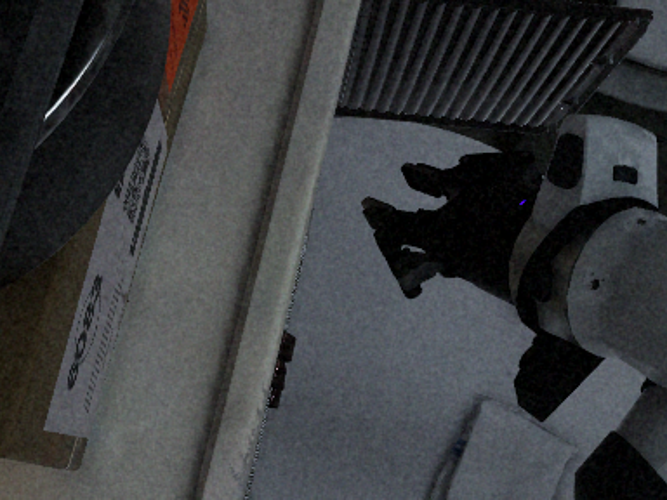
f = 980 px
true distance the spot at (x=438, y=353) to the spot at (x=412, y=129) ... 0.33m.
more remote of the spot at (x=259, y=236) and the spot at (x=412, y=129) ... The spot at (x=412, y=129).
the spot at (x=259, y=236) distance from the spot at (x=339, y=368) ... 0.82m.
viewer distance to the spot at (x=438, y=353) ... 1.34m.
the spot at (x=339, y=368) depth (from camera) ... 1.32m.
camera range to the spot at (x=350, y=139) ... 1.40m.
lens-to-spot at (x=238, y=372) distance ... 0.50m.
